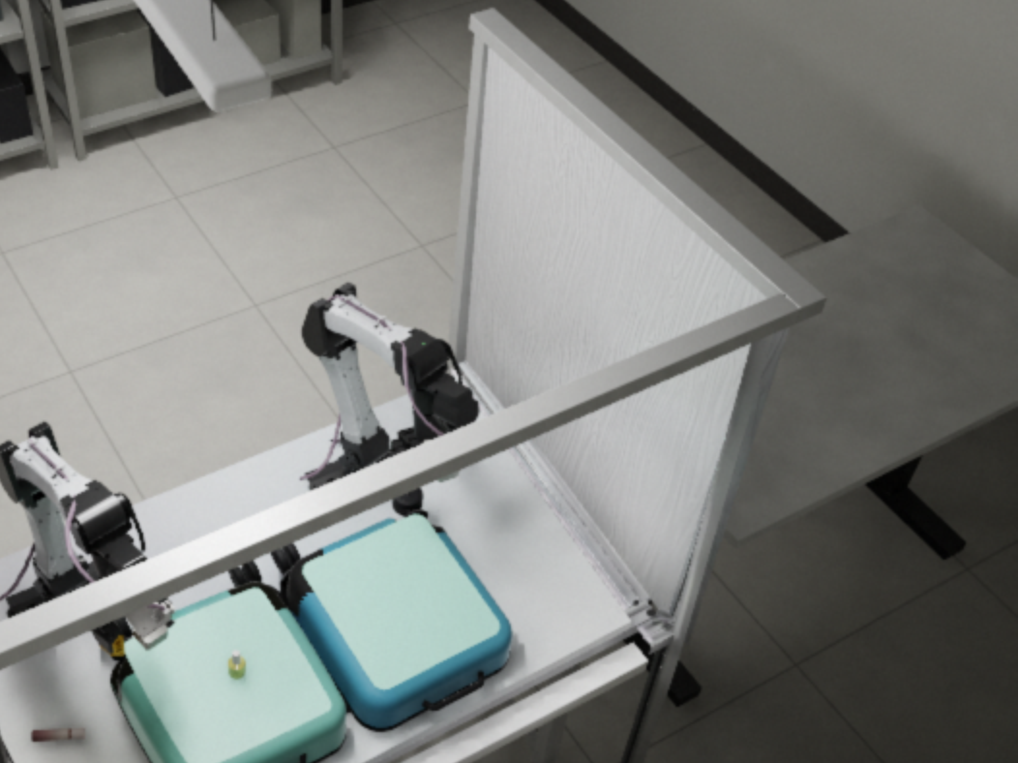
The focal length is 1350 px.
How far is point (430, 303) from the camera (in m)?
4.190
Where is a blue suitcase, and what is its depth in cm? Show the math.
Location: (380, 653)
Opposite edges: (133, 731), (475, 573)
Apparent span = √((475 - 133)² + (731 - 573)²) = 377 px
Real span ≈ 66.0 cm
Distance from the camera = focal length × real span / apparent span = 1350 × 66.0 / 377 = 236.3 cm
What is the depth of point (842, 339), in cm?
303.4
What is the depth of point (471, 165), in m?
2.584
